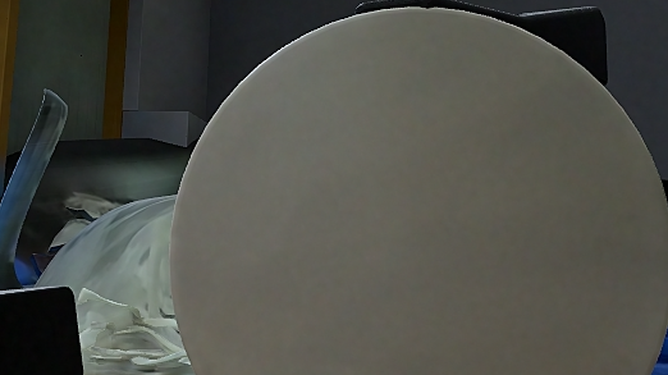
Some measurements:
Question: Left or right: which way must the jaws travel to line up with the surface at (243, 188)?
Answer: Left, I think.

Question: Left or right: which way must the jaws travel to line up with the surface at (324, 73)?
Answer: Left, I think.

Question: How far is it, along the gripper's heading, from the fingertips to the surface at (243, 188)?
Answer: The surface at (243, 188) is 0.021 m ahead.

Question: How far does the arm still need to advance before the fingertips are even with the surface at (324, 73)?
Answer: 0.028 m ahead.

